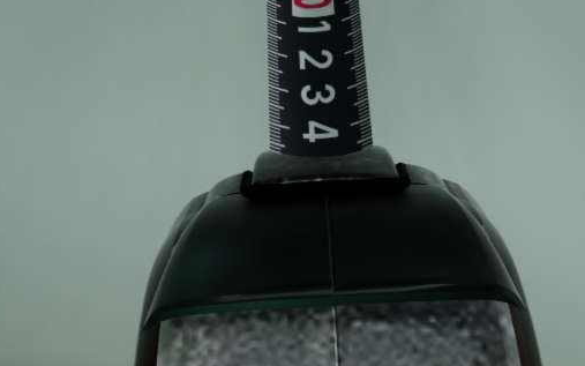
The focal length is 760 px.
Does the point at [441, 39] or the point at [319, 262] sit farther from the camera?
The point at [441, 39].
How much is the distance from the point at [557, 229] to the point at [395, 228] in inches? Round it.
Roughly 8 inches.
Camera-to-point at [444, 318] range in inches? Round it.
Roughly 3 inches.
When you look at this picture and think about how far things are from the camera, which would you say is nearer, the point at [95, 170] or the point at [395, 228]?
The point at [395, 228].
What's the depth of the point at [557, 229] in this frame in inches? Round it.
Roughly 10 inches.
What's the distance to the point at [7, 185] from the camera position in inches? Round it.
Roughly 11 inches.
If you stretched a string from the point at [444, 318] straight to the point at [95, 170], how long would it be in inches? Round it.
Roughly 8 inches.
